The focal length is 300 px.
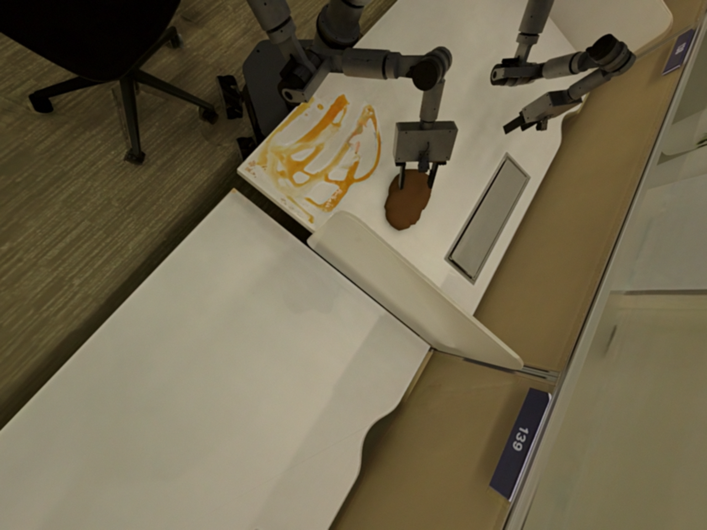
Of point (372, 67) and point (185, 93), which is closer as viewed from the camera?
point (372, 67)

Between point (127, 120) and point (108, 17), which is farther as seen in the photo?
point (127, 120)

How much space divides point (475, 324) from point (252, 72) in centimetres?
132.8

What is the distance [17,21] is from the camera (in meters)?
0.83

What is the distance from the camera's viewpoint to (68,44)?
2.830 feet

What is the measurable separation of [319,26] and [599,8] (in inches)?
43.62

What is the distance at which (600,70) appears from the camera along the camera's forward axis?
2.485 ft

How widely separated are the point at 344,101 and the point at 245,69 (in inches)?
26.39

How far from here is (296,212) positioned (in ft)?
2.61

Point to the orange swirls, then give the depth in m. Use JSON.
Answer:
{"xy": [365, 110], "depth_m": 0.903}

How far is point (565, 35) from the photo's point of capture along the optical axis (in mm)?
1294

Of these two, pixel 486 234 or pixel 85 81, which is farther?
pixel 85 81

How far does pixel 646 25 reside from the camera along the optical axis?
3.732ft

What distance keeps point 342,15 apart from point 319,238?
0.69m

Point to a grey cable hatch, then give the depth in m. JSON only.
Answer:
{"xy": [476, 252], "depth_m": 0.994}

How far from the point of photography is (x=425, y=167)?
753mm

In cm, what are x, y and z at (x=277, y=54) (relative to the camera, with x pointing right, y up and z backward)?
(-33.3, 92.1, -132.4)

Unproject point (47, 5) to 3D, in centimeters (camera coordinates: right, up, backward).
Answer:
(-86.7, 73.4, -85.6)

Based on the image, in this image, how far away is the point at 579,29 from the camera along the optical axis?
125.6cm
